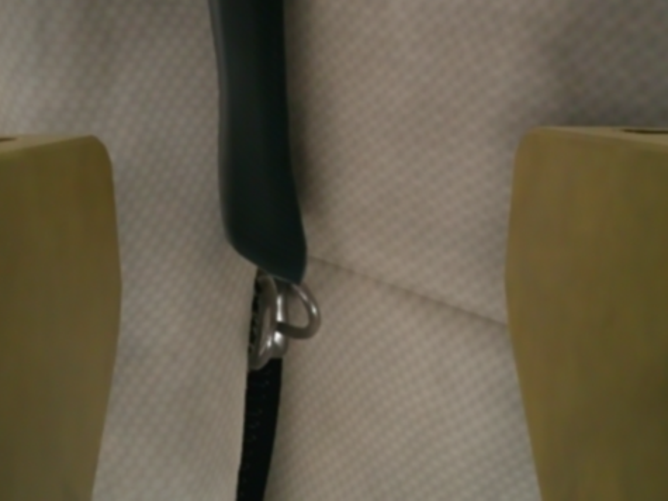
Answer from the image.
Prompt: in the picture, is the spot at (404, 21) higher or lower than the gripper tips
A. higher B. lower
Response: A.

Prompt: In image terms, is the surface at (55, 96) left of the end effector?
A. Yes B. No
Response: A.

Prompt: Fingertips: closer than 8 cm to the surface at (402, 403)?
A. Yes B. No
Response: A.

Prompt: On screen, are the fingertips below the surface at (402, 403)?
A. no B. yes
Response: A.

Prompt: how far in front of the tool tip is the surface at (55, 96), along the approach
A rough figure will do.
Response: 1 cm

